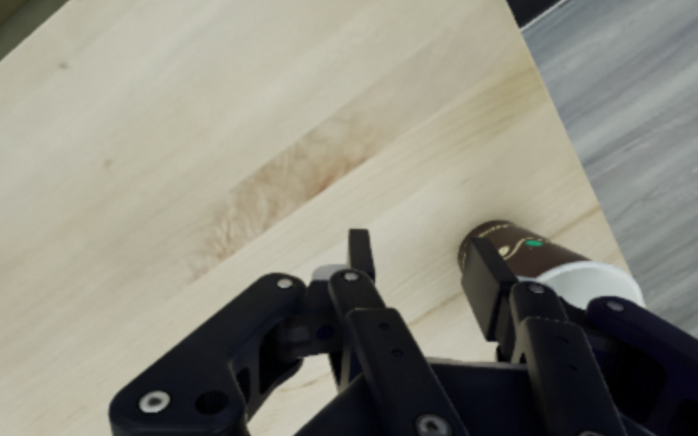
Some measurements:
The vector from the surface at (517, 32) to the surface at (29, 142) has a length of 34 cm.
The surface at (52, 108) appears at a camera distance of 28 cm.
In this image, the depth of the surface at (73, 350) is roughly 35 cm.
